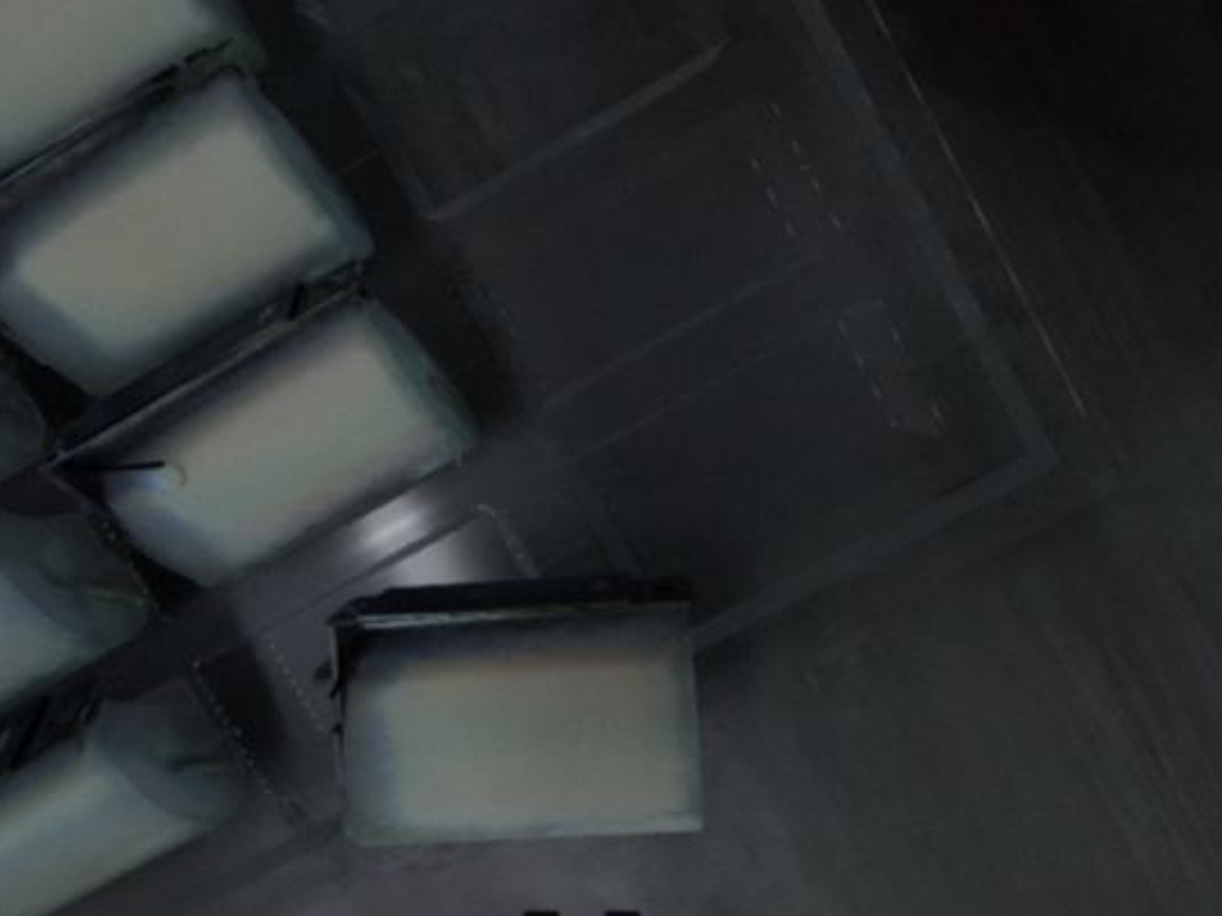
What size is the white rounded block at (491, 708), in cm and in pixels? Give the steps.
Actual span ≈ 6.8 cm
Edge pixels: (335, 716), (695, 699)
Span in pixels = √((695 − 335)² + (716 − 699)²) = 360 px
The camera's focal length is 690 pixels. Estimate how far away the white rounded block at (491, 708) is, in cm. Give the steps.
Distance from the camera = focal length × actual span ÷ span in pixels = 690 × 6.8 ÷ 360 = 13.0 cm
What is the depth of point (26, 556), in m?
0.149
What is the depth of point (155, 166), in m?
0.133
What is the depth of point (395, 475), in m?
0.148
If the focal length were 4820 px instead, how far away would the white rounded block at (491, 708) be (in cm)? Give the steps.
Distance from the camera = focal length × actual span ÷ span in pixels = 4820 × 6.8 ÷ 360 = 91.0 cm
